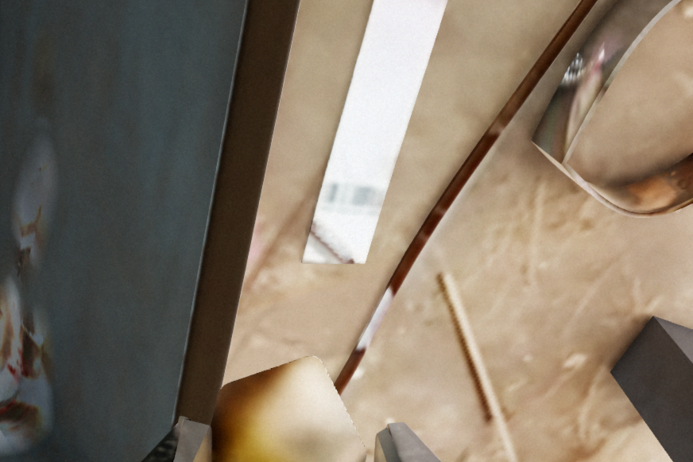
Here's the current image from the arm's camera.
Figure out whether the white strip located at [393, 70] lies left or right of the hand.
Right, that's it.
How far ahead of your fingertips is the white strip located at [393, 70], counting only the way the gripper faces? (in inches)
10.6 in more.
